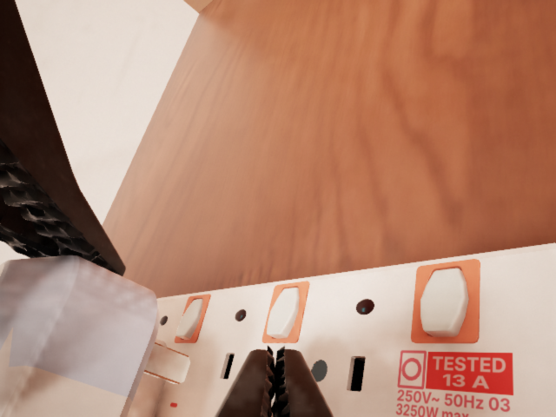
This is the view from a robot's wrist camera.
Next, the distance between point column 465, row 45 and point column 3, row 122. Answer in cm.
17.3 cm
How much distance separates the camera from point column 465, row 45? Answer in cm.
18.6 cm
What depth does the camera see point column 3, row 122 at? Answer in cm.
7.0 cm
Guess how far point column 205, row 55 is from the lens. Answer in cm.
45.4 cm
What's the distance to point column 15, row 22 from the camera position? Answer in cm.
6.9 cm
